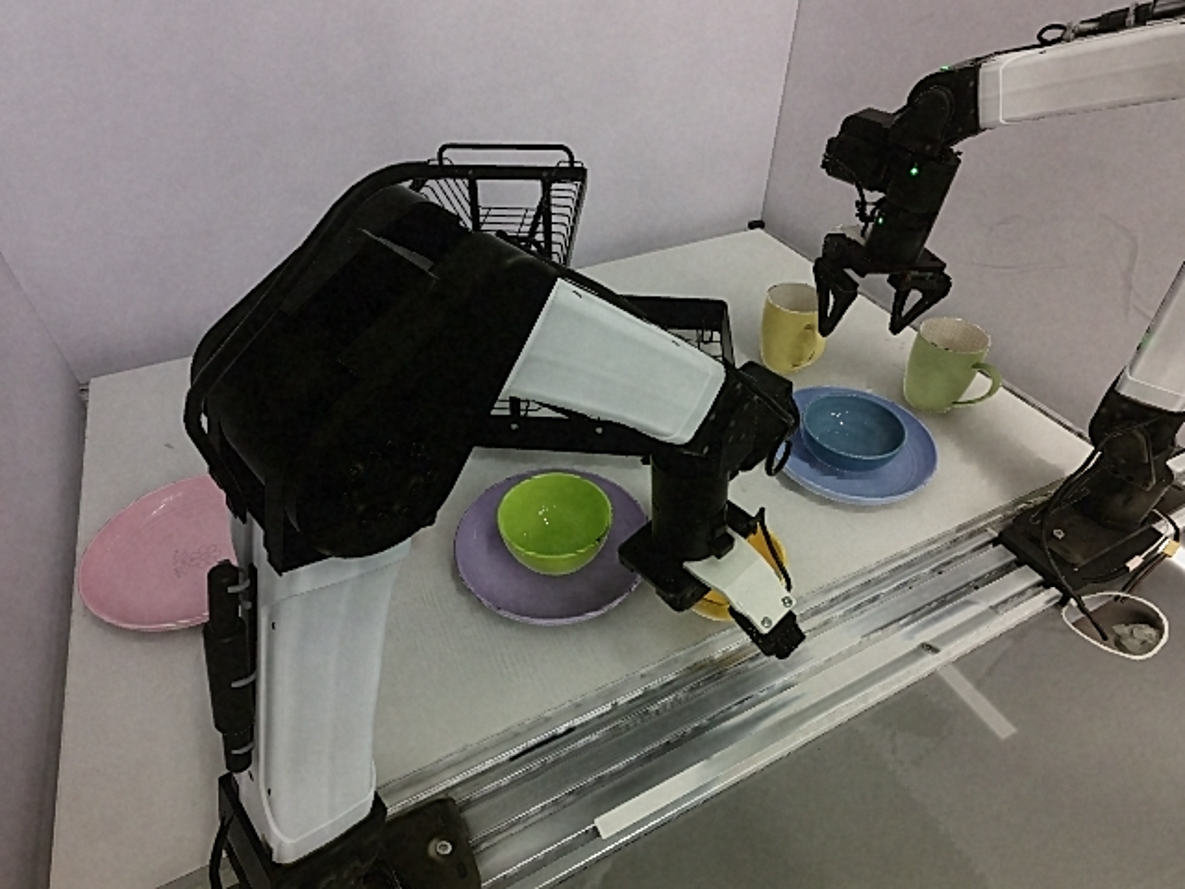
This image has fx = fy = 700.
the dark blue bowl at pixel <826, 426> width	12 cm
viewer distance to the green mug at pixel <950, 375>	84 cm
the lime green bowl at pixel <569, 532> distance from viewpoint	73 cm
